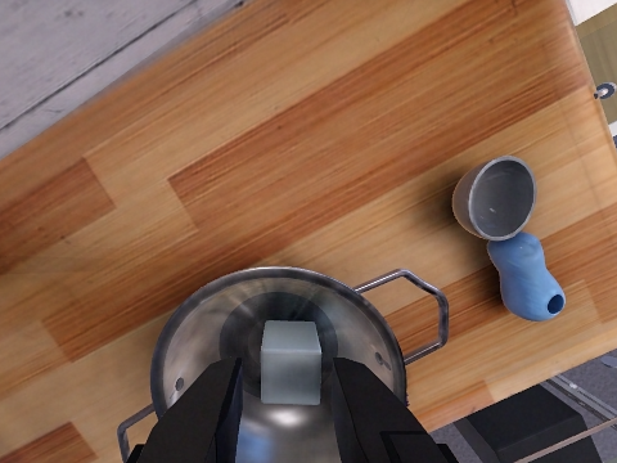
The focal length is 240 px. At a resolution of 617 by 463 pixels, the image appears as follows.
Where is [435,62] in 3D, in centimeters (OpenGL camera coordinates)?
(5.8, 8.0, -12.4)

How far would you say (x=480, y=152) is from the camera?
13.3cm

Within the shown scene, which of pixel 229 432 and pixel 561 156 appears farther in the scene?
pixel 561 156

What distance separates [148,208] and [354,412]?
122 millimetres

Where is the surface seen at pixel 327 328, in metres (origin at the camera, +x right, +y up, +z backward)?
(0.007, -0.047, -0.122)

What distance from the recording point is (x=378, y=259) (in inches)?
5.33

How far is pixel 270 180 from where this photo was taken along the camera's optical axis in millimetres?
122

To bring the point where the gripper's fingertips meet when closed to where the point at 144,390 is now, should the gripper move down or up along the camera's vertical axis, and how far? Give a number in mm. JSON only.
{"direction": "down", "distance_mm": 37}

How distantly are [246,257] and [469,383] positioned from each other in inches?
5.75

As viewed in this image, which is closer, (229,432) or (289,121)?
(229,432)

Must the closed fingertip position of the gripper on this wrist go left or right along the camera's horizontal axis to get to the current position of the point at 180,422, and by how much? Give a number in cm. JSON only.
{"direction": "left", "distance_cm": 2.2}

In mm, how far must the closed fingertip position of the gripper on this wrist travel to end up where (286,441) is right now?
47

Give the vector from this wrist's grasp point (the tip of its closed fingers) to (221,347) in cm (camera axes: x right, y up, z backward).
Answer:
(-3.4, -0.2, -1.9)

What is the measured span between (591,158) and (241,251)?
0.181 m

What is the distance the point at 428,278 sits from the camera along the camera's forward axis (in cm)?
14.0

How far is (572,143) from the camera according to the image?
13.9 centimetres

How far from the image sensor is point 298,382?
0.321 feet

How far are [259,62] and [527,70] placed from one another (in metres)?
0.127

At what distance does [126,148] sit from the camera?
0.111 meters

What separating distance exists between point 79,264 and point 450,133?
7.97 inches

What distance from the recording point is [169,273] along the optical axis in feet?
0.401

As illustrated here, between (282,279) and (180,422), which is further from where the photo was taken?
(282,279)

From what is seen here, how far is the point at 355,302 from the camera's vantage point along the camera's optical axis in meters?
0.092

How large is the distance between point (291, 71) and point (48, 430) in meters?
0.244

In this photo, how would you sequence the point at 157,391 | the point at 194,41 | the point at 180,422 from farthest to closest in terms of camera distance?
the point at 194,41
the point at 157,391
the point at 180,422

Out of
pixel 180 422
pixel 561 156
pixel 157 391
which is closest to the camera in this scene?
pixel 180 422

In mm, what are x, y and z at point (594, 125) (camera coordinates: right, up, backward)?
(136, 51, -138)
